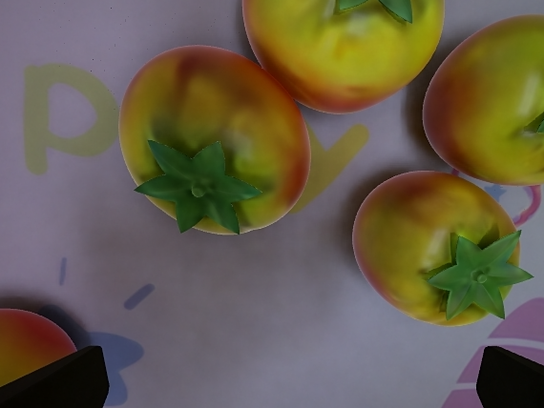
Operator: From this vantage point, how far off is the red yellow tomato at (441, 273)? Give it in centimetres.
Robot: 12.1
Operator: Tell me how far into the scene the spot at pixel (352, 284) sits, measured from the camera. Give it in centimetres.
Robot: 18.9
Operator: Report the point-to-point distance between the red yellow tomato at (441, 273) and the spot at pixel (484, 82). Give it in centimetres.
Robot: 7.3
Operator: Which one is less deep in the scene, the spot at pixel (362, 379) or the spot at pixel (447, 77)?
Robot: spot at pixel (447, 77)
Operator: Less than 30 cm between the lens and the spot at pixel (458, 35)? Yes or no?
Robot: Yes
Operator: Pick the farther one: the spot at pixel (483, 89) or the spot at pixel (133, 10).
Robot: spot at pixel (133, 10)
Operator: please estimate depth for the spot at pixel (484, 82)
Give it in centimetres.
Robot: 11.7
